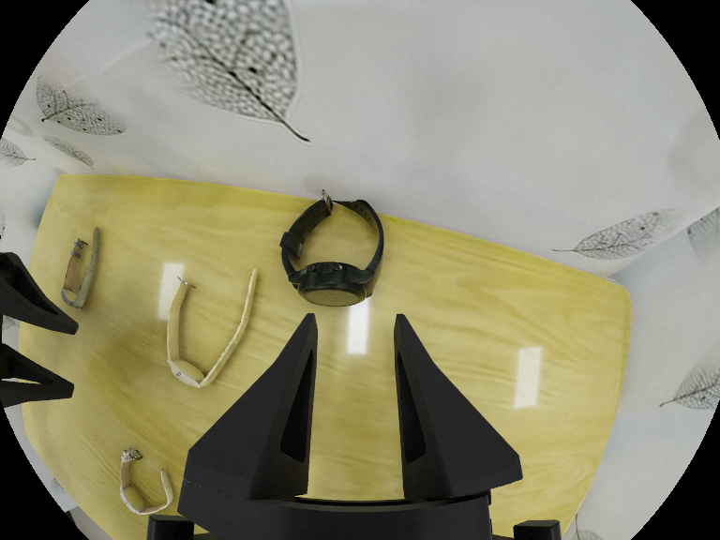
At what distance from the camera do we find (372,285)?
18.3 cm

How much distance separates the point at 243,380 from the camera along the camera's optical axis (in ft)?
0.632

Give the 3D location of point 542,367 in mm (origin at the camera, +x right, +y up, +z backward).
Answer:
(170, -91, -193)

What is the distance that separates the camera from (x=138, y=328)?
0.654 ft

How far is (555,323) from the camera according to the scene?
201mm

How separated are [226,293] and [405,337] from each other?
176mm

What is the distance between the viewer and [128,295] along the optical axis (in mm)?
206

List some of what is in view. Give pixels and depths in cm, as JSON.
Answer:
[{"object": "grey watch", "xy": [73, 299], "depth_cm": 18.7}, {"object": "beige watch", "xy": [181, 367], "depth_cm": 16.9}, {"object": "white watch", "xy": [127, 457], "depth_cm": 15.7}, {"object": "black watch", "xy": [326, 285], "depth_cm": 15.9}]

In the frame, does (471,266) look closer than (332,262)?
No

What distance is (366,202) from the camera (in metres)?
0.196

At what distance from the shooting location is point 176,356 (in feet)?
0.597

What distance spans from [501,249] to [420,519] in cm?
22.6

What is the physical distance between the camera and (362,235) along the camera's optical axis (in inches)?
8.59

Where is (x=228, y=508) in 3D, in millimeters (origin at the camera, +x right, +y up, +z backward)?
(-28, -51, -35)

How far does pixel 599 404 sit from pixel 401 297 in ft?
0.885

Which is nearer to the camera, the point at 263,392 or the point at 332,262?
the point at 263,392

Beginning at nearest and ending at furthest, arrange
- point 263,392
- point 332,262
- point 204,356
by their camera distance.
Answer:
1. point 263,392
2. point 332,262
3. point 204,356

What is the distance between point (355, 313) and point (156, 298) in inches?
7.84
